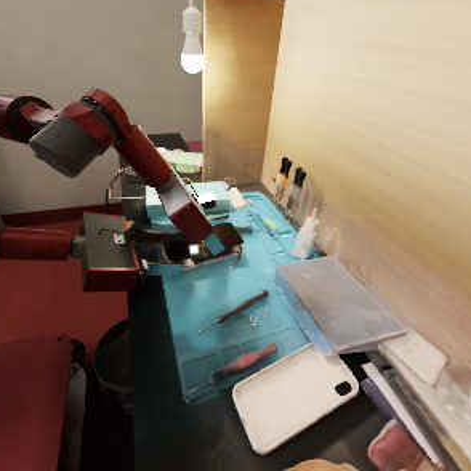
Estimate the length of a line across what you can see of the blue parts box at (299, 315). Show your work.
Physical span ≈ 15.9 cm
Edges: (273, 277), (328, 355)
Span in pixels = √((328 - 273)² + (355 - 277)²) = 95 px
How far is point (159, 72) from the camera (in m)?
1.576
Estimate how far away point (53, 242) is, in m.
0.413
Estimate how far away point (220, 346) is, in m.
0.407
